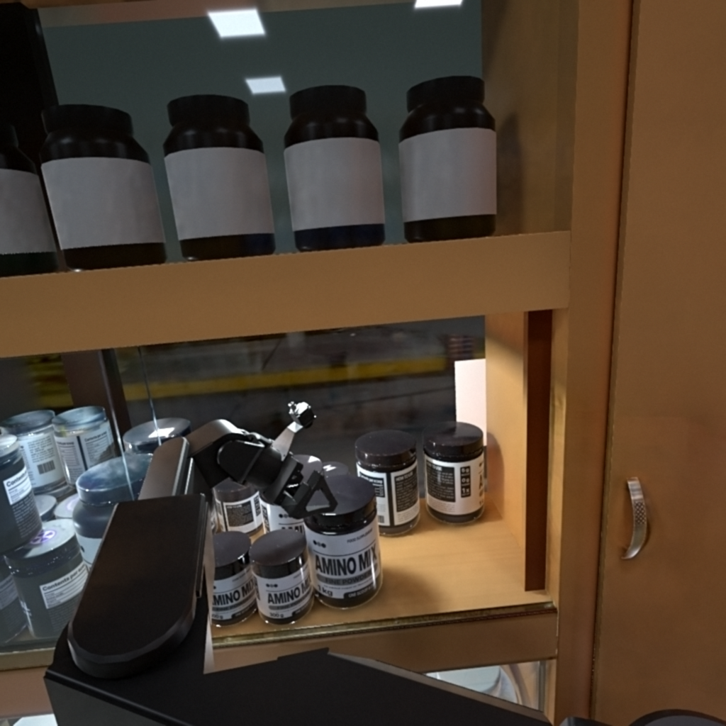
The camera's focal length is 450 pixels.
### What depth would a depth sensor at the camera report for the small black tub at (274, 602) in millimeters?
702

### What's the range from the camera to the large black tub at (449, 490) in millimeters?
905

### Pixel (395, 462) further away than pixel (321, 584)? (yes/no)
Yes

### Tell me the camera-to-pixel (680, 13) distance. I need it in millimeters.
490

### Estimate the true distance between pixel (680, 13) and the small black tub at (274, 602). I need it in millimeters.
912

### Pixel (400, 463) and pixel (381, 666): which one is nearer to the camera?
pixel (381, 666)

